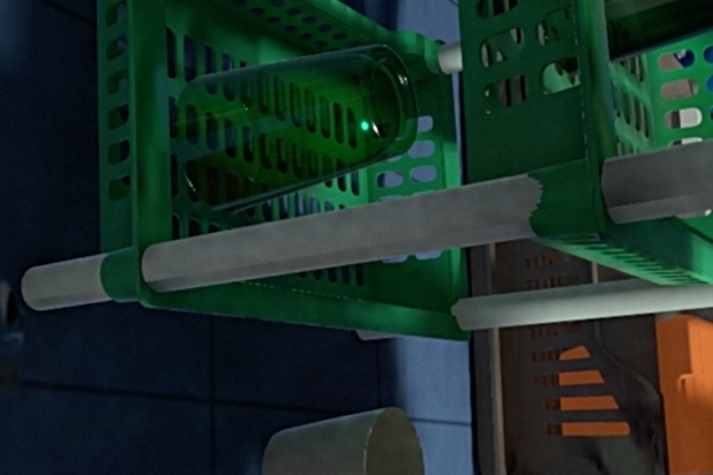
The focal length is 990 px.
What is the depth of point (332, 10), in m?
0.634
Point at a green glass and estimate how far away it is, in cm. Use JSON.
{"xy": [325, 102], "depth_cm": 50.3}
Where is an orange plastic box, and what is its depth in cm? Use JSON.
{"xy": [693, 423], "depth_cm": 73.7}
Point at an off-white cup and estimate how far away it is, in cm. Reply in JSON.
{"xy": [315, 474], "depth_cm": 58.6}
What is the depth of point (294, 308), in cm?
52.6
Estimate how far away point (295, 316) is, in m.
0.526
